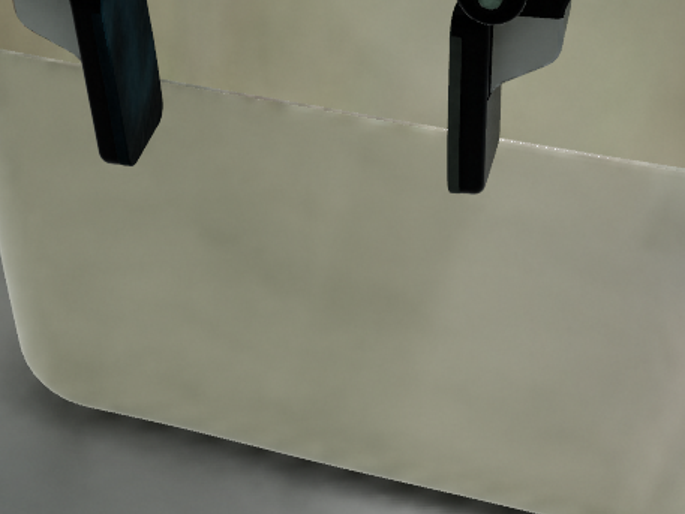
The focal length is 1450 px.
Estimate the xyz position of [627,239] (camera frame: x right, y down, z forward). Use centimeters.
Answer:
(7.1, -0.4, 36.0)

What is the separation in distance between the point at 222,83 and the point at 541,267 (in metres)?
0.24

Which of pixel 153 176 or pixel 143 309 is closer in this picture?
pixel 153 176

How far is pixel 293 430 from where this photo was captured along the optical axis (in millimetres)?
435

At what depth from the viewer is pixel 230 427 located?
444 millimetres

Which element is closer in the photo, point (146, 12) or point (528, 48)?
point (528, 48)

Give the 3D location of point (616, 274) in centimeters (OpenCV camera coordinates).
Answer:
(6.9, 0.5, 36.6)

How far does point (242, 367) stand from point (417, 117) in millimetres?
177

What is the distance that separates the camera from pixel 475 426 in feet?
1.35

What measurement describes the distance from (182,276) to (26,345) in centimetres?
7.3

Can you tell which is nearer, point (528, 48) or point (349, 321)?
point (528, 48)

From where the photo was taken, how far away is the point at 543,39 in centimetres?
25.3

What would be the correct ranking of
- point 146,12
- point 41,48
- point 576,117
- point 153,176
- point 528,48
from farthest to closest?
point 576,117, point 41,48, point 153,176, point 146,12, point 528,48

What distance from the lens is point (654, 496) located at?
40.7 cm

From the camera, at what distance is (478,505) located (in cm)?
44.4

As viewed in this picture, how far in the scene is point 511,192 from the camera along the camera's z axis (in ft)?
1.19

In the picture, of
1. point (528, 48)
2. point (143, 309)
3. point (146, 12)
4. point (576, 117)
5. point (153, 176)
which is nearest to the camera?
point (528, 48)

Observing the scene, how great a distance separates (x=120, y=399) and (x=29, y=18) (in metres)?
0.20

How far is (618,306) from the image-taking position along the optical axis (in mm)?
372

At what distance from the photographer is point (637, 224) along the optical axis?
356 mm

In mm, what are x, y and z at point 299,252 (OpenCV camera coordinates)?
(-12, -1, 396)

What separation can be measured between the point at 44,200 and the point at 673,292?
7.02 inches

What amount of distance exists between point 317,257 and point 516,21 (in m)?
0.15
